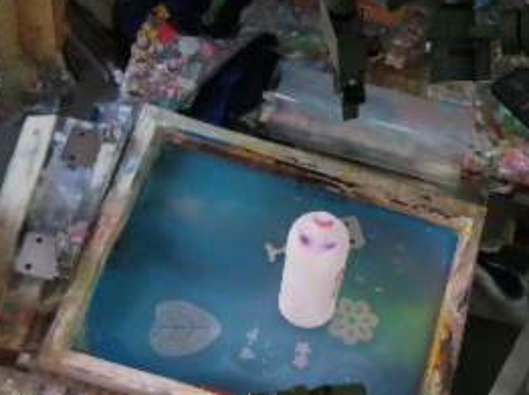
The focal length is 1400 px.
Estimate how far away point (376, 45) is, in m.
1.944
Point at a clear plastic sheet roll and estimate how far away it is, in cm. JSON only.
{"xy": [408, 140], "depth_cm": 215.2}
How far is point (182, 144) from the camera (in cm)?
216.8
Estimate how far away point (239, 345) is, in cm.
200.7
